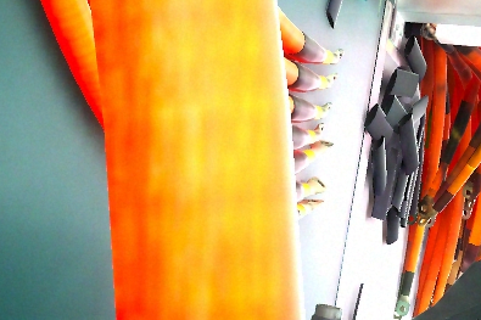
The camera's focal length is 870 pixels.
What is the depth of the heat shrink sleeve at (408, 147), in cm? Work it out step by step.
True size ≈ 6.4 cm
Opposite edges: (404, 115), (412, 172)
Size in the image = √((412 - 404)² + (172 - 115)²) = 58 px
Depth = focal length × true size / size in the image = 870 × 6.4 / 58 = 96.0 cm
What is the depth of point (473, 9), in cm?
88.3
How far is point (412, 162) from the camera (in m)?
0.94
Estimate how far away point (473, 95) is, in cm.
106.0
